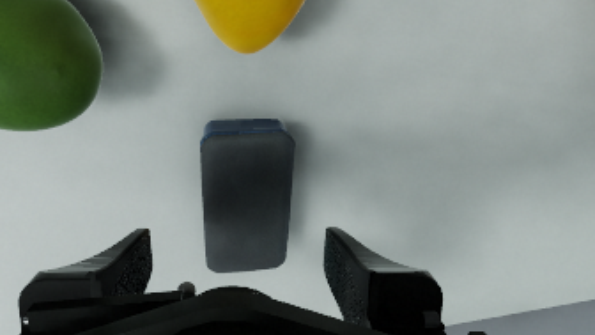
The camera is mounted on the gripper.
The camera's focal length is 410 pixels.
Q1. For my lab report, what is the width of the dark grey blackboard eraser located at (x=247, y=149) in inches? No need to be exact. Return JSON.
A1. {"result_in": 2}

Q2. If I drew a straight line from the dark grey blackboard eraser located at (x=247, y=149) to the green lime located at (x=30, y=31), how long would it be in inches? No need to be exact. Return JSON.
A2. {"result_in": 5}

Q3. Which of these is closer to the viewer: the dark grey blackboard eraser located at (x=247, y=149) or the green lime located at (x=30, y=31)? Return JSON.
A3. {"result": "green lime"}

